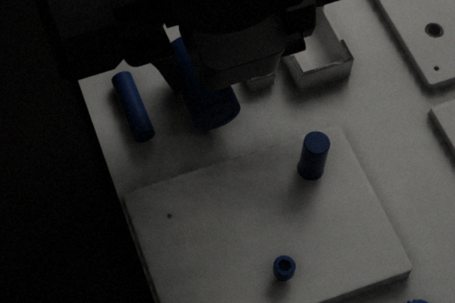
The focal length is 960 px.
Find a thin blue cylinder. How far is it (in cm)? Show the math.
Position in the image: (144, 127)
Edge pixels: (119, 72), (146, 141)
Size in pixels = √((146 - 119)² + (141 - 72)²) = 74 px
Real size ≈ 5.2 cm
Distance from the camera = focal length × real size / size in pixels = 960 × 5.2 / 74 = 67.5 cm
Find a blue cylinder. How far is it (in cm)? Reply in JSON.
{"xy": [311, 168], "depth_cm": 59.8}
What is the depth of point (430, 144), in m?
0.637
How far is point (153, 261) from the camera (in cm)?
58.5
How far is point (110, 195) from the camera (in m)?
0.634
